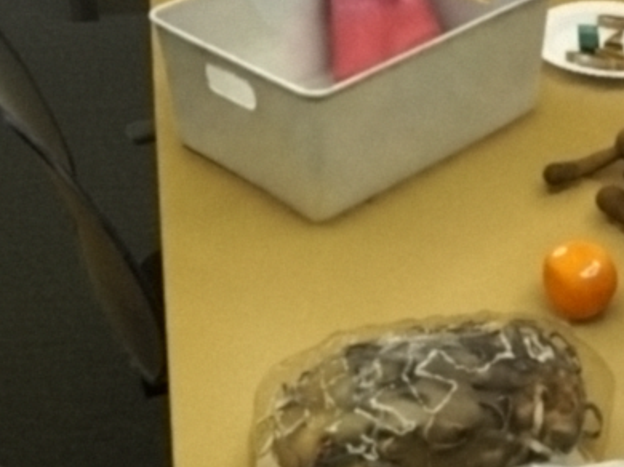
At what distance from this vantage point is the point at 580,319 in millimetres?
1267

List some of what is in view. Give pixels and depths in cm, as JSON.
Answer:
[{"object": "chair", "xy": [138, 298], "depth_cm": 155.8}, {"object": "clear bag", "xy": [437, 400], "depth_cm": 101.9}, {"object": "orange fruit", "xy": [588, 287], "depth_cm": 123.3}, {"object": "white box", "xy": [282, 115], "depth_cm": 137.0}]

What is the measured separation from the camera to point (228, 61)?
1403mm

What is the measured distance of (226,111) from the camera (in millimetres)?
1460

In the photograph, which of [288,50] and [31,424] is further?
[31,424]

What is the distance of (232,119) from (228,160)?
6.0 cm

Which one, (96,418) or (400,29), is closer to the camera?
(400,29)

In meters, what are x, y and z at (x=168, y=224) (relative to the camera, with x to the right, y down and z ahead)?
(-0.150, -0.009, 1.429)

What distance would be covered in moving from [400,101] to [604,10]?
0.523 meters

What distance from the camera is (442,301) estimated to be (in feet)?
4.259

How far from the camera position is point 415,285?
1322 mm

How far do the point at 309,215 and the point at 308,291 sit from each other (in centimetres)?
12.3

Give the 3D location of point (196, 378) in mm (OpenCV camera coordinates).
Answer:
(-104, 130, 1215)

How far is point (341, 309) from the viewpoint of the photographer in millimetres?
1293

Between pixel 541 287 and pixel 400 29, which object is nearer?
pixel 541 287

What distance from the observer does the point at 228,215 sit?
1.441 meters

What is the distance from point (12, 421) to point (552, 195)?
1578 millimetres

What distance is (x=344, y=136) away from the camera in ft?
4.516
